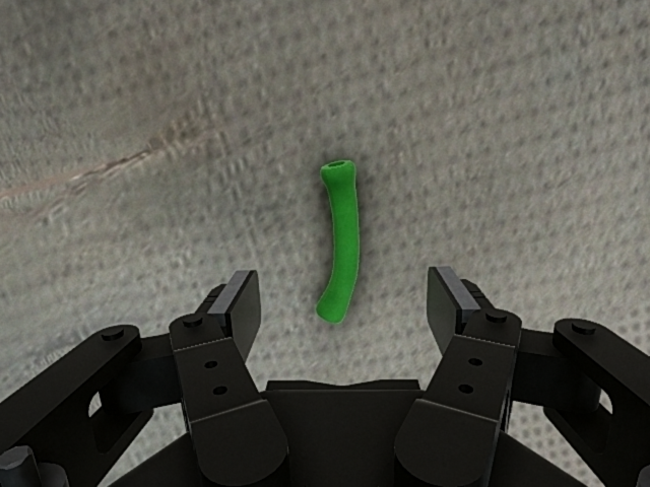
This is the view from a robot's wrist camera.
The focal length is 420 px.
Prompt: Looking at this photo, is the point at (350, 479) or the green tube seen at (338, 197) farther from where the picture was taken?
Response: I think the green tube seen at (338, 197).

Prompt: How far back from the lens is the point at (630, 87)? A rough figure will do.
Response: Roughly 19 cm.

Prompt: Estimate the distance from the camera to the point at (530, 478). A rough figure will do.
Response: Roughly 6 cm from the viewpoint.

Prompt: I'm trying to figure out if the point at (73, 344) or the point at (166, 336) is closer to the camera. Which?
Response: The nearer one is the point at (166, 336).

